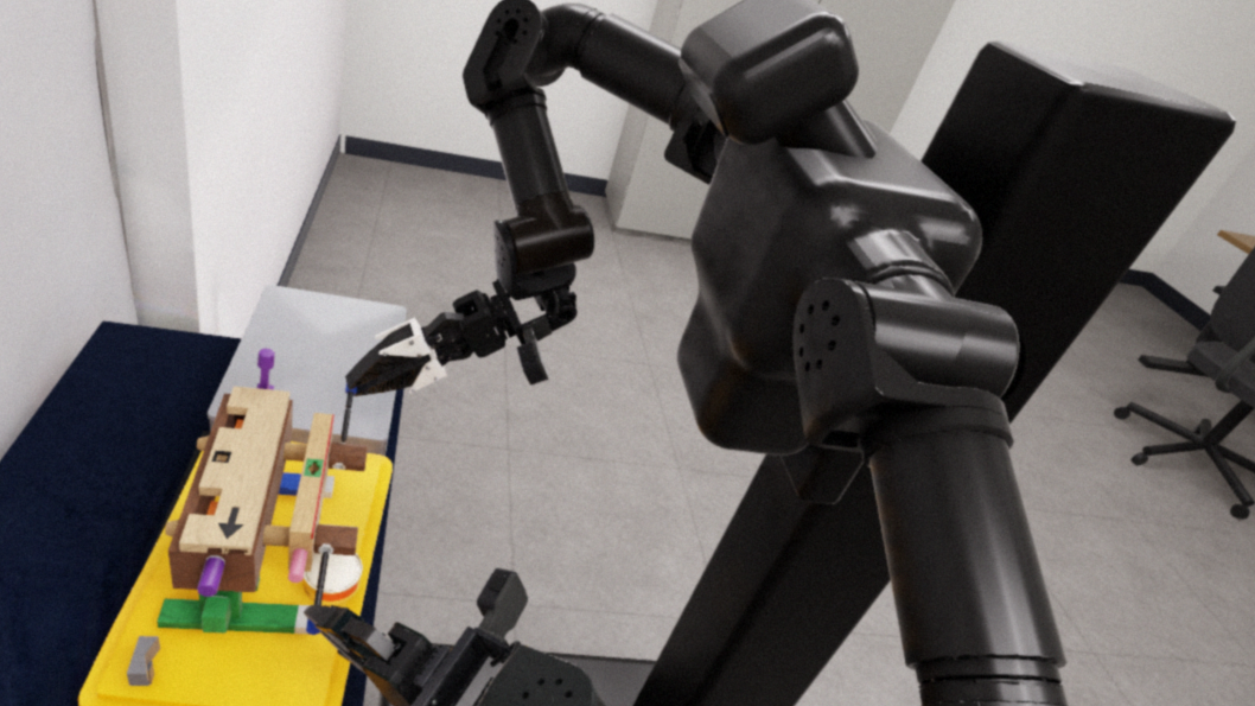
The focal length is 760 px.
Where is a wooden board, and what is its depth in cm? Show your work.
Location: (243, 476)
Edge pixels: (206, 464), (269, 480)
Span in pixels = √((269 - 206)² + (480 - 464)²) = 65 px
Actual span ≈ 7.6 cm
Depth = focal length × actual span / span in pixels = 760 × 7.6 / 65 = 88.9 cm
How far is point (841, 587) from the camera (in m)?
0.98
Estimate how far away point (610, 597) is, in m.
2.14
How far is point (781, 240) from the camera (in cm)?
64.5
